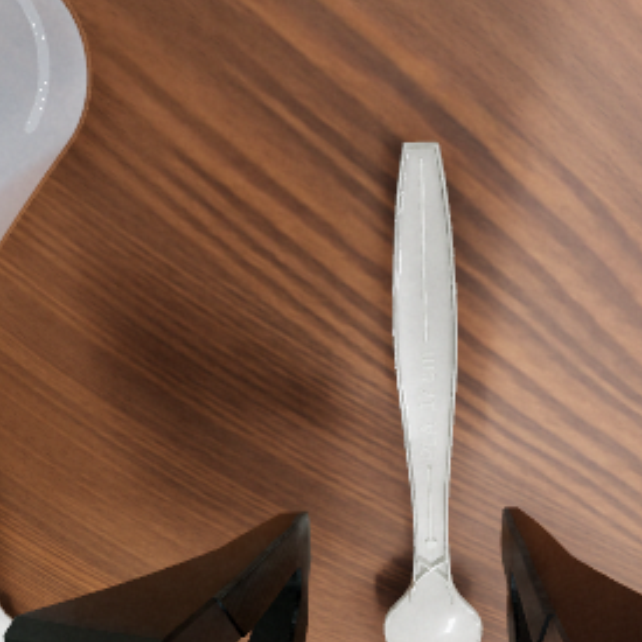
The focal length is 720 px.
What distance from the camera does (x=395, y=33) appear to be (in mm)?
118

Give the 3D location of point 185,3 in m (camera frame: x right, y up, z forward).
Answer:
(-0.026, 0.056, 0.121)

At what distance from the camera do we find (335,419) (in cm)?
16.5

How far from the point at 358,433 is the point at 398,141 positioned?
0.230 feet

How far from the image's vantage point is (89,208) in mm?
147

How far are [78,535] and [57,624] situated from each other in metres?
0.138

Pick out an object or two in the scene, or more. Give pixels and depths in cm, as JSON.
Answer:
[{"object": "white fork", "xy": [426, 194], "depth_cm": 13.0}]

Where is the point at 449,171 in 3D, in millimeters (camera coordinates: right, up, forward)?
(24, 28, 130)

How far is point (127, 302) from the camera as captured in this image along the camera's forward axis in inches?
6.19

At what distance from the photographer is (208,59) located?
0.413 ft

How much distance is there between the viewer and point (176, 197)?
0.466 ft

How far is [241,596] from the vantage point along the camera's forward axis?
100mm

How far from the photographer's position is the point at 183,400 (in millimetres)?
170
